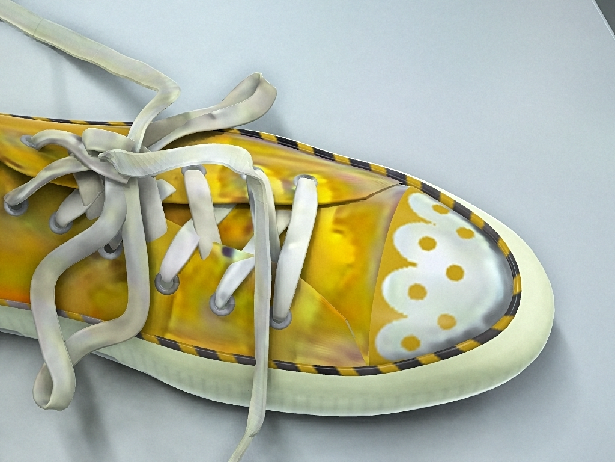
How far from point (187, 321) is point (405, 122)? (in m) 0.121 m
I'd like the distance from the camera to point (187, 321). (in m) 0.655 m
Could you work out the distance between point (391, 271) and point (158, 458)? (in m) 0.097 m
Estimate the true distance between point (364, 147) and point (125, 399). (in m) 0.118 m
From the camera, how far is point (125, 399)? (in m) 0.688 m
Is distance camera to point (29, 118) smaller than 1.1 m? (Y/N) Y
Compute the depth of point (405, 122) in camera coordinates. (in m) 0.731 m
Is point (364, 147) more than 1 m from where the picture was taken? (Y/N) N
